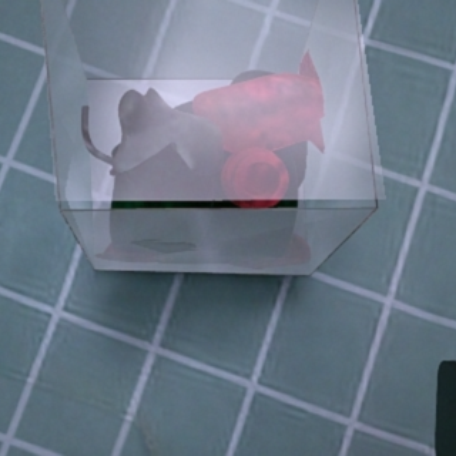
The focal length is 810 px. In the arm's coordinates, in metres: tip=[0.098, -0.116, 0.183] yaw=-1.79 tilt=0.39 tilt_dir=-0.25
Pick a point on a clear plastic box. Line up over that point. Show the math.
Clear plastic box: at (288, 71)
Going straight down, the gripper lands at: (187, 391)
Gap right in the picture ≈ 0.026 m
Gap up in the picture ≈ 0.078 m
Picture right, in the arm's axes = (cos(yaw), sin(yaw)) = (cos(-1.79), sin(-1.79)) = (-0.217, -0.976)
Picture up, in the arm's axes = (-sin(yaw), cos(yaw)) = (0.976, -0.217)
Move = gap right · picture right + gap up · picture up = 0.026 · (-0.217, -0.976) + 0.078 · (0.976, -0.217) = (0.070, -0.042) m
Target = tip + move = (0.098, -0.116) + (0.070, -0.042) = (0.168, -0.158) m
Length of the move = √(0.070² + (-0.042)²) = 0.082 m
Lined up already (within 0.02 m)? 0.082 ≥ 0.02, so no
